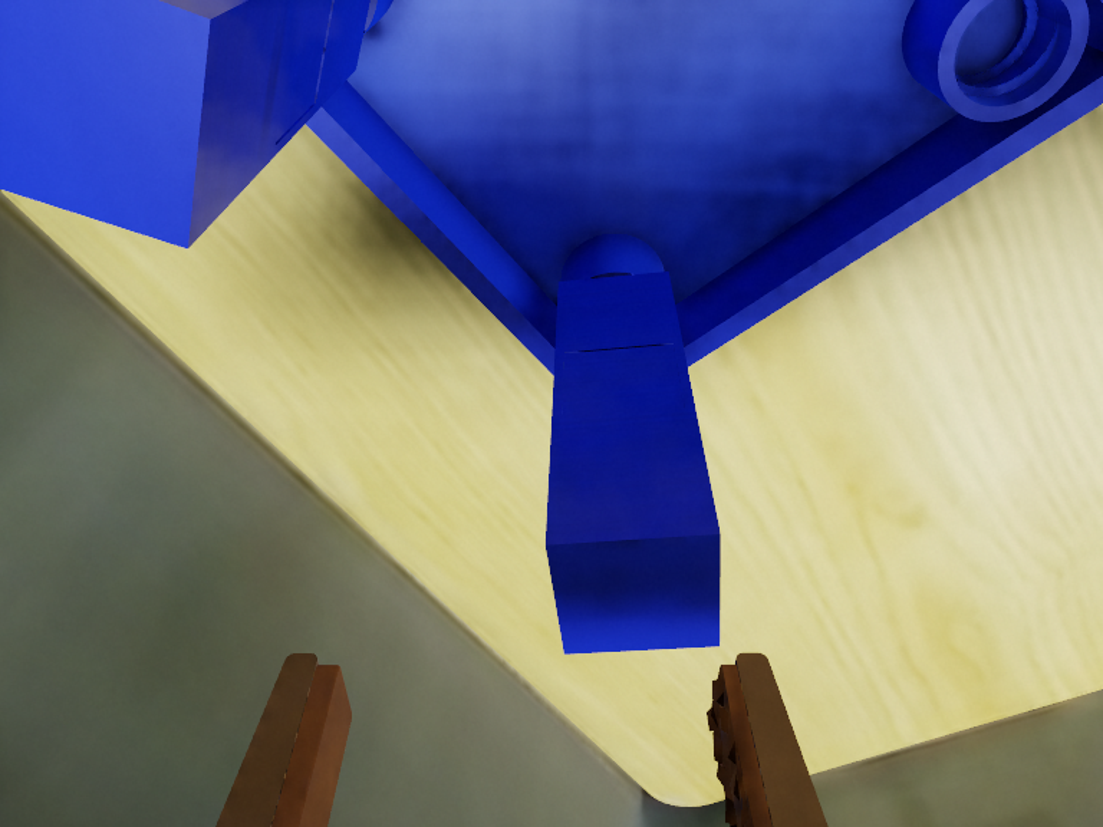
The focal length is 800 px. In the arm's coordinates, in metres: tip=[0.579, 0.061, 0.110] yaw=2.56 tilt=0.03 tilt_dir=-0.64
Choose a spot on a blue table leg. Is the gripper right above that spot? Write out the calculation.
Blue table leg: at (642, 506)
Going straight down, the gripper lands at: (555, 238)
Offset right in the picture ~ 0.018 m
Offset up in the picture ~ 0.001 m
Picture right, in the arm's axes = (cos(yaw), sin(yaw)) = (cos(2.56), sin(2.56)) = (-0.836, 0.549)
Picture up, in the arm's axes = (-sin(yaw), cos(yaw)) = (-0.549, -0.836)
Move = offset right * picture right + offset up * picture up = 0.018 * (-0.836, 0.549) + 0.001 * (-0.549, -0.836) = (-0.016, 0.009) m
New position = tip + move = (0.579, 0.061) + (-0.016, 0.009) = (0.563, 0.070) m
Distance to move = sqrt((-0.016)**2 + 0.009**2) = 0.018 m
Lined up (within 0.02 m)? 0.018 < 0.02, so yes
